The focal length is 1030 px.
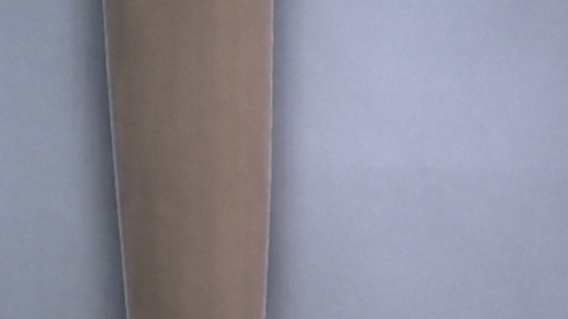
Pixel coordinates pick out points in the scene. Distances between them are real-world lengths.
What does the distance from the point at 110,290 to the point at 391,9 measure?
5.8cm

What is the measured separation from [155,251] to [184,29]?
0.096 ft

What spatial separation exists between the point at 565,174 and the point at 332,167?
0.03 meters

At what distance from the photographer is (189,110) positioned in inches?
5.27

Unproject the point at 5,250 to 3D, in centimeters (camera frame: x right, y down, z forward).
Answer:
(-4.2, 1.4, 15.4)

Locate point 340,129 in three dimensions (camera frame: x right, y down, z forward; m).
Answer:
(0.008, -0.004, 0.149)

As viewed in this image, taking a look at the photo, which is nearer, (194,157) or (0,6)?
(194,157)

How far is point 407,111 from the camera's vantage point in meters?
0.15

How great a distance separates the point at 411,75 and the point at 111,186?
0.05 metres

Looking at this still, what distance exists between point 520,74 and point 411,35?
17mm

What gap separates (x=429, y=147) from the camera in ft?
0.48

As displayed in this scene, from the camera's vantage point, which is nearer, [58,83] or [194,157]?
[194,157]

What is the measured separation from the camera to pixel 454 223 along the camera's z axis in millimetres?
147

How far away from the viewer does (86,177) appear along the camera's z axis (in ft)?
0.50

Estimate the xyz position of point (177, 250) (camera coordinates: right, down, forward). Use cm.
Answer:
(-1.4, 1.2, 13.3)

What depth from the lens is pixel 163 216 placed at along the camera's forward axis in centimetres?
13.4

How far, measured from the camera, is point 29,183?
0.15 meters

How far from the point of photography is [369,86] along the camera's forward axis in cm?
14.9

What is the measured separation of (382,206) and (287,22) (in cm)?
3.0

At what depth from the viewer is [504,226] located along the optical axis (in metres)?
0.15
